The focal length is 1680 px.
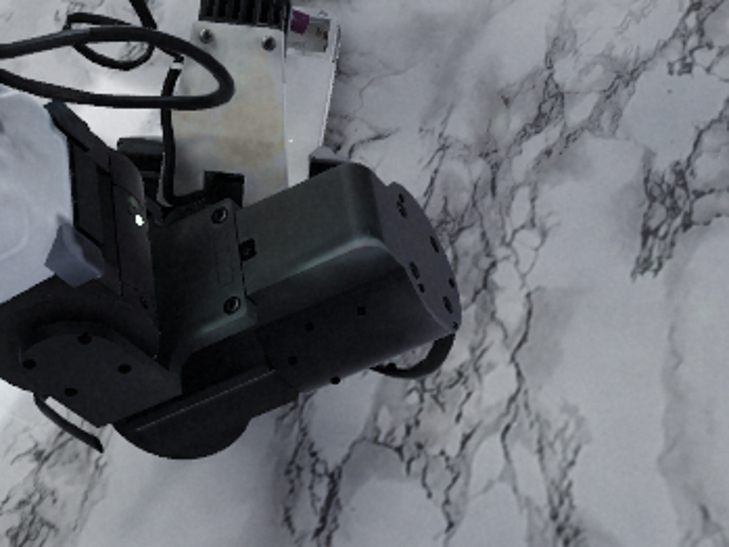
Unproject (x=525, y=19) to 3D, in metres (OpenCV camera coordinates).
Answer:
(0.078, -0.124, 0.841)

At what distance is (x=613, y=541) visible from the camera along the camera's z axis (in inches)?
26.59

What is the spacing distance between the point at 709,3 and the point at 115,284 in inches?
16.87

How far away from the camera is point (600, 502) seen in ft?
2.249

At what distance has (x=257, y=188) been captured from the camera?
2.174 ft

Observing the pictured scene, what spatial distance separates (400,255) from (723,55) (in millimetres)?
326

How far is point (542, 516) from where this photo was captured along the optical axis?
681 mm

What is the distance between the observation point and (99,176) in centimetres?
55.1

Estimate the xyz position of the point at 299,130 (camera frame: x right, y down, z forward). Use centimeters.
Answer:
(-3.0, -6.5, 77.5)

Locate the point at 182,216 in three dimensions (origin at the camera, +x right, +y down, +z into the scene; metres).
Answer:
(-0.072, -0.023, 0.662)

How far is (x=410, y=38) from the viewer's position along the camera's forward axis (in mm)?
834

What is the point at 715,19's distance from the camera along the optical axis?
842mm

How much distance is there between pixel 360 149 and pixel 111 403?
267 millimetres

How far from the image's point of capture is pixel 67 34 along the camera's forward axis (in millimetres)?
443

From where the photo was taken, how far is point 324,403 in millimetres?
711
